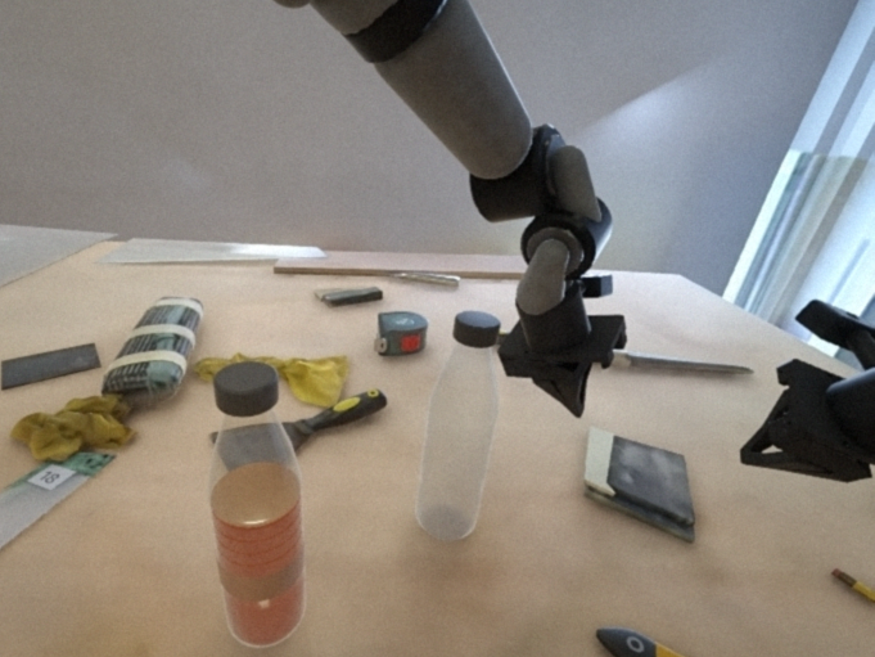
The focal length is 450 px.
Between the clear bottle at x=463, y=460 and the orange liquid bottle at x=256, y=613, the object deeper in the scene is the clear bottle.
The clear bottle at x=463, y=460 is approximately 5.3 centimeters in width.
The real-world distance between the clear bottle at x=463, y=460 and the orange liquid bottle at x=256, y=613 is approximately 17.3 centimeters.
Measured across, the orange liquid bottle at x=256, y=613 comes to 5.2 centimeters.
